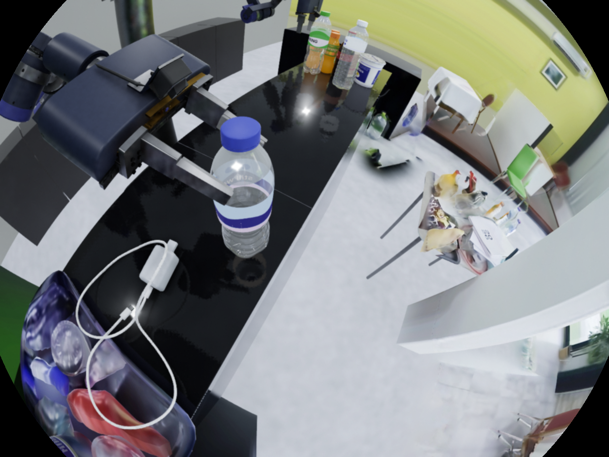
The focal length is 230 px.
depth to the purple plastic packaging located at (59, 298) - 0.189 m
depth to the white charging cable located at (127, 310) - 0.229 m
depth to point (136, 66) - 0.121 m
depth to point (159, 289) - 0.247 m
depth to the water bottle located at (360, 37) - 0.458 m
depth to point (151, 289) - 0.246 m
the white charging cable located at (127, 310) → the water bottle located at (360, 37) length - 0.783 m
